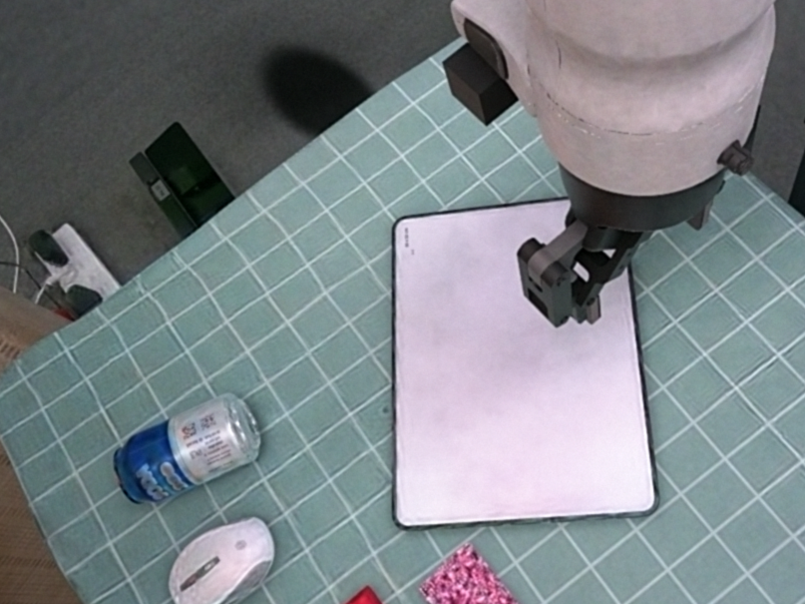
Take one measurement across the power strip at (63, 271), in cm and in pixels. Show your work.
True span ≈ 10.7 cm
Edges: (48, 284), (90, 249)
Span in pixels = √((90 - 48)² + (284 - 249)²) = 55 px
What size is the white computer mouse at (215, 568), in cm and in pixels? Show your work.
True span ≈ 9.6 cm
Edges: (170, 592), (273, 540)
Span in pixels = √((273 - 170)² + (592 - 540)²) = 115 px
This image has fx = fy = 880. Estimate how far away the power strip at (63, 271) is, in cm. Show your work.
Depth = focal length · true span / span in pixels = 880 · 10.7 / 55 = 171.2 cm
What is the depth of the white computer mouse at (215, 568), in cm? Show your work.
Depth = focal length · true span / span in pixels = 880 · 9.6 / 115 = 73.5 cm
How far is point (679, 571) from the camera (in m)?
0.702
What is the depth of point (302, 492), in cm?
78.5
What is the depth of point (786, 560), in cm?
69.1
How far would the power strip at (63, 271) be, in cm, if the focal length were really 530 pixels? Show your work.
Depth = focal length · true span / span in pixels = 530 · 10.7 / 55 = 103.1 cm
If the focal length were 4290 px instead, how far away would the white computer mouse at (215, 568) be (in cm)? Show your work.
Depth = focal length · true span / span in pixels = 4290 · 9.6 / 115 = 358.1 cm
